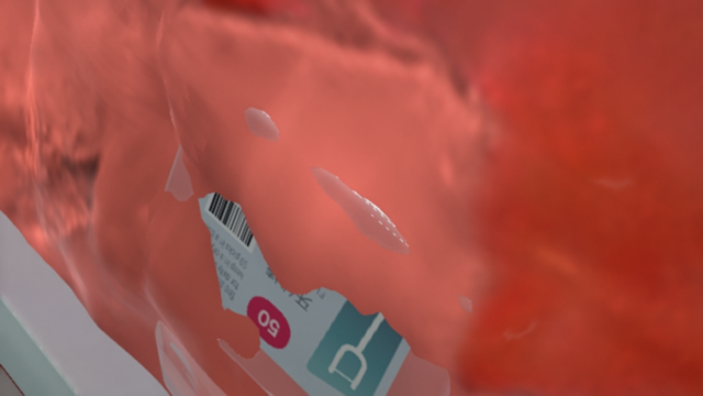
1. From the camera's point of view, how much farther is point 140,67 than point 515,156? (in millimeters) Format: JSON
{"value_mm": 50}
2. From the camera's point of view, how much farther is point 93,299 than point 471,51? (in millimeters) Format: JSON
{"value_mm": 82}
3. How far into the scene is the box @ 315,358, counting from the camera? (in millimeters) Format: JSON
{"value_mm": 260}
4. does point 470,227 sit further than 100mm away from the lens
Format: JSON
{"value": true}
5. Point 465,163 — depth? (in millimeters) Format: JSON
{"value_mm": 229}
6. Determine whether point 437,189 is located at a distance greater than 100mm from the camera. Format: JSON
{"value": true}
7. How far from the box @ 315,358 is point 515,156? (in millimeters) Format: JSON
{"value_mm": 65}
